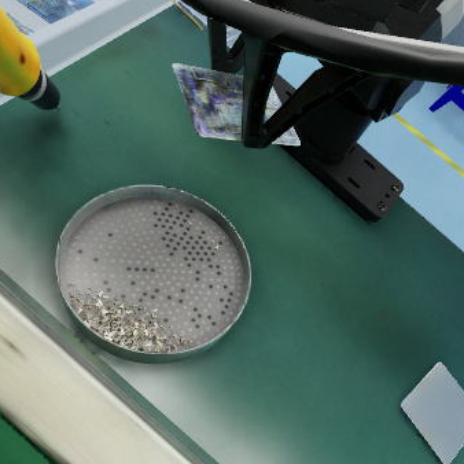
What's the actual width across the round metal screw tray at (190, 282)? Answer: 13.2 cm.
As seen in the photo, which lies farther from the camera: the pale rail or the round metal screw tray at (190, 282)? Answer: The round metal screw tray.
